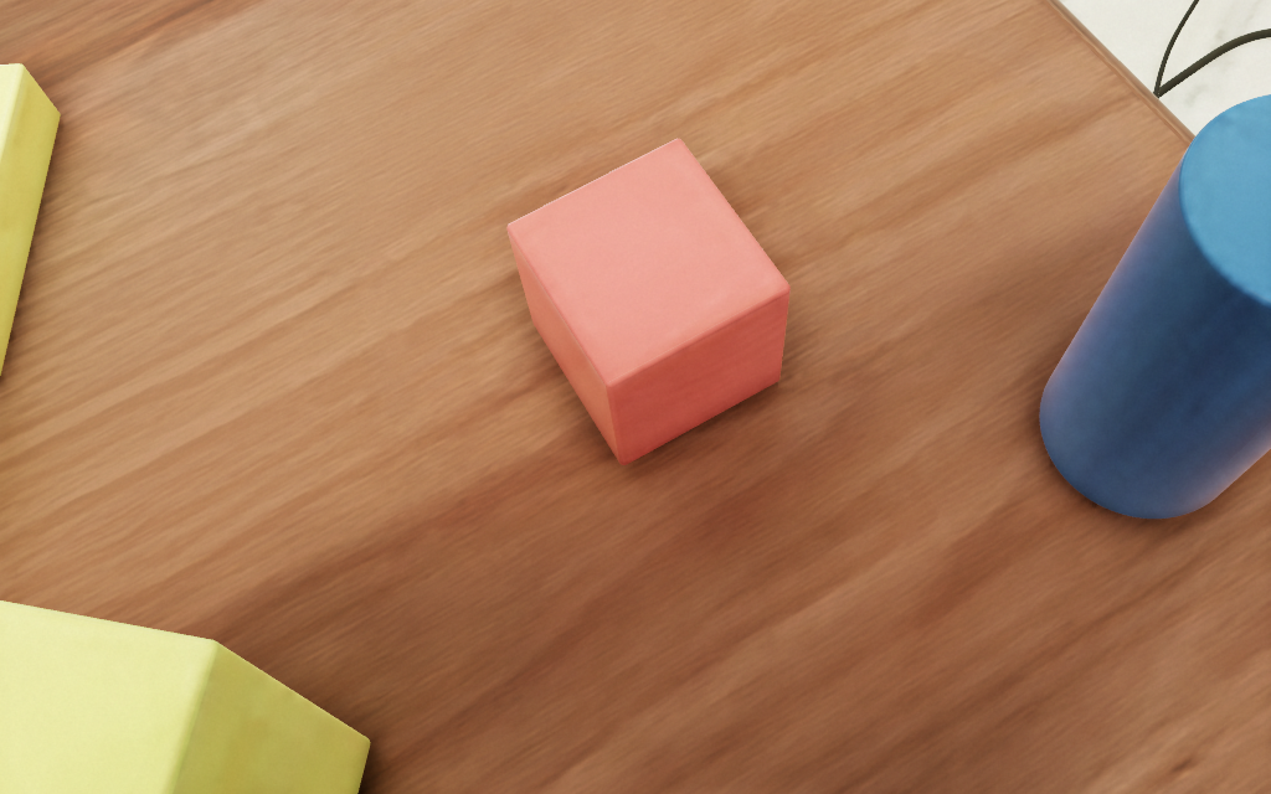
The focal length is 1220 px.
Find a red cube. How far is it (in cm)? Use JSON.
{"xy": [668, 345], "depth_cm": 16.2}
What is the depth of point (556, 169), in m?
0.21
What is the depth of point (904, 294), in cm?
19.7
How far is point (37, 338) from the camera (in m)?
0.20
